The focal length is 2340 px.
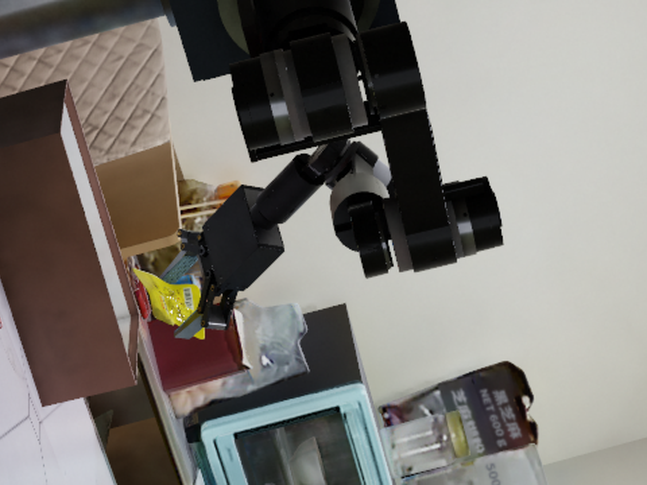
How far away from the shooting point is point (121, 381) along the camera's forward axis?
2.92 metres

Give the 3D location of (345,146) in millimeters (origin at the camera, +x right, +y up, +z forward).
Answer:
(26, 113, 2741)

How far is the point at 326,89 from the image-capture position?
216.0cm

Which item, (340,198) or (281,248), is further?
(281,248)

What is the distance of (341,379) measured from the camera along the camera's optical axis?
3958 millimetres

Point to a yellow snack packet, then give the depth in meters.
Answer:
(181, 305), 2.979 meters

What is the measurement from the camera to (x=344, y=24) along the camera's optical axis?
2.27 meters

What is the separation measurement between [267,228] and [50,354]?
1.046 ft

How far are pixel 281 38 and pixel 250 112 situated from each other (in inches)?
4.17

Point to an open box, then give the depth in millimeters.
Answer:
[93, 293], 2878 millimeters

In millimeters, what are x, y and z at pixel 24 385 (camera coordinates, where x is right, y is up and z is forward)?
(-362, -174, 2841)

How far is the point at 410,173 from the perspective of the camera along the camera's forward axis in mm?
2288

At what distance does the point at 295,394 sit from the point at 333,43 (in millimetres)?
1826

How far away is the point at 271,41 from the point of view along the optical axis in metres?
2.26

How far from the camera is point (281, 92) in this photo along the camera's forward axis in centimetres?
216.5

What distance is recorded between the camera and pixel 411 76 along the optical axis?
2166mm

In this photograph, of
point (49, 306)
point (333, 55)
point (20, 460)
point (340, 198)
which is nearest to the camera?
point (333, 55)

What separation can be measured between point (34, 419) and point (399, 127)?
0.81 m

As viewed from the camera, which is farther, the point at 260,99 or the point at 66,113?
the point at 66,113
